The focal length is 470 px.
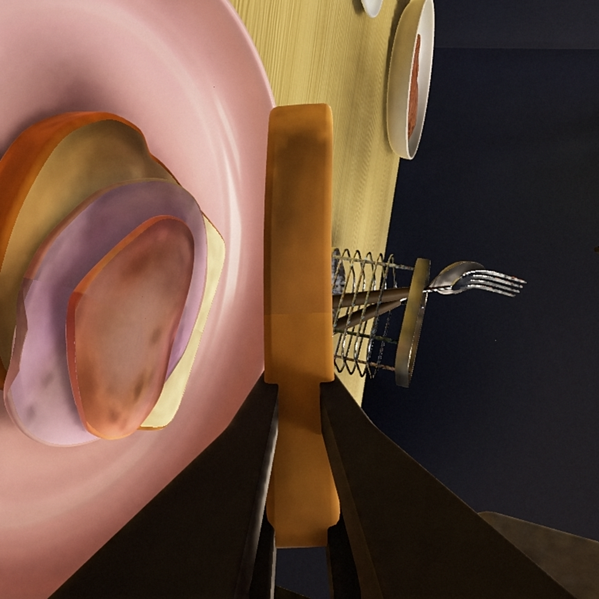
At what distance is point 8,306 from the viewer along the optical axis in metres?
0.117

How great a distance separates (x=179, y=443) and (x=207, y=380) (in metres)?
0.035

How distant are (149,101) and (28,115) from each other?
5.4 cm

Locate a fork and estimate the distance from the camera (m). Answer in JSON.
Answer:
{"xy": [458, 285], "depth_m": 0.425}

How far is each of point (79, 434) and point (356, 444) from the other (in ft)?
0.341

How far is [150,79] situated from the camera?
17.4cm

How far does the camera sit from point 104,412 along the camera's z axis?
0.141 metres

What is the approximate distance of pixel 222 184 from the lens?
0.767 feet

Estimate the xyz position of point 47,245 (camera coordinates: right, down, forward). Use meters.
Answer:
(-0.065, -0.014, 0.121)

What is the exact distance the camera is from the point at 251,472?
0.220 ft

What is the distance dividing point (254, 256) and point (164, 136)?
86 millimetres

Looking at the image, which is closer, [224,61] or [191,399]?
[224,61]

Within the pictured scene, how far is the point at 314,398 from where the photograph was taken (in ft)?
0.329

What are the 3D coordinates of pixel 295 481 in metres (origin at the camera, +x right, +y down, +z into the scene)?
(-0.001, 0.037, 0.096)

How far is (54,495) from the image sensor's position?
162 millimetres

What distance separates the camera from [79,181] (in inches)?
5.19

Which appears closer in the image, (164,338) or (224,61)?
(164,338)

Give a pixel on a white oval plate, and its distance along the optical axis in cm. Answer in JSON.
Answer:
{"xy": [423, 23], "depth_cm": 66.6}

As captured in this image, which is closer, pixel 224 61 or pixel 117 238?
pixel 117 238
